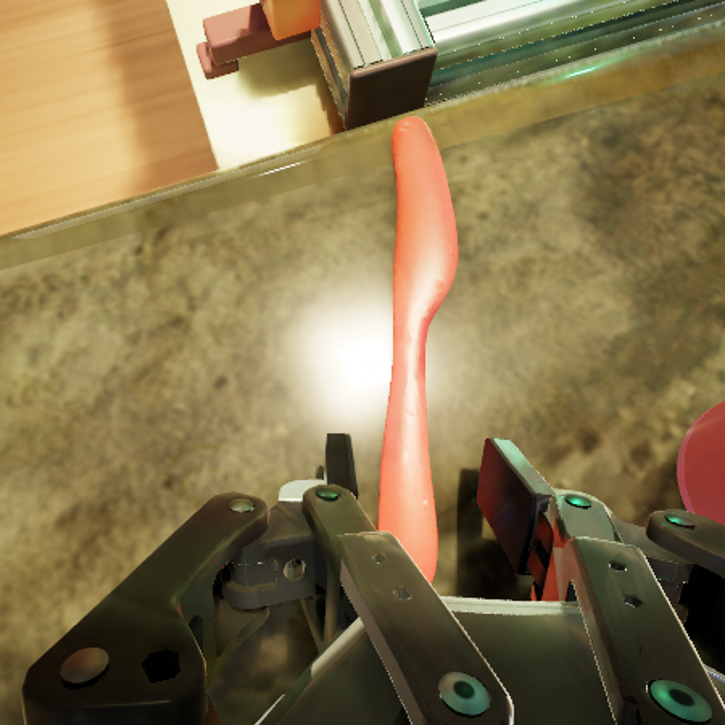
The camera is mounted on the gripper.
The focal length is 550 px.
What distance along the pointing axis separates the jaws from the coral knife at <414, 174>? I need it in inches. 2.5
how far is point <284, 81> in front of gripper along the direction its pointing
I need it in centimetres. 14.9
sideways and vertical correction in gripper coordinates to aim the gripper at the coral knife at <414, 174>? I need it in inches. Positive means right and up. (0.3, 3.5)
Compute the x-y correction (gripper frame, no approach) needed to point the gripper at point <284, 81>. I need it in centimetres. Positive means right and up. (-4.5, 13.8)
